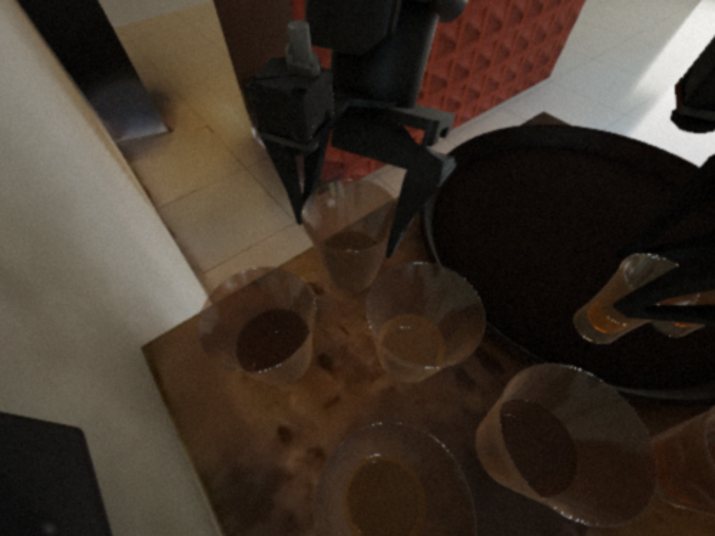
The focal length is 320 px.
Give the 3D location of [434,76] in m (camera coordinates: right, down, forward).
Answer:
(0.423, -1.044, 1.835)

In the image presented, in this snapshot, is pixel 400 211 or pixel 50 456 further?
pixel 400 211

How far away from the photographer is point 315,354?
0.277 meters

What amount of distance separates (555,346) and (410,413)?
0.142 m

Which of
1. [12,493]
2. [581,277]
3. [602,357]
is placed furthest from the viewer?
[581,277]

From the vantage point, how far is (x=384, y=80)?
180mm

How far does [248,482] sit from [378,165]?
1981 millimetres

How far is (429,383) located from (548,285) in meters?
0.157

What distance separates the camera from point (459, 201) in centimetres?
38.3

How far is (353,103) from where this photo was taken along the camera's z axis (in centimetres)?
15.7

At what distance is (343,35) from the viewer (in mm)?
169

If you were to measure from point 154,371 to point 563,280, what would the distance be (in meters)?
0.392

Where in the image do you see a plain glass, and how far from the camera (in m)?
(252, 311), 0.253 m

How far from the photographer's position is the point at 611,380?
264 millimetres

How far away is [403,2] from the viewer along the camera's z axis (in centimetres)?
16.3

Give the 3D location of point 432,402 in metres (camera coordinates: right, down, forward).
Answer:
(0.060, 0.111, 0.255)

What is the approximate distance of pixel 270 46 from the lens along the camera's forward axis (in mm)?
1421

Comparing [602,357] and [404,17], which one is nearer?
[404,17]
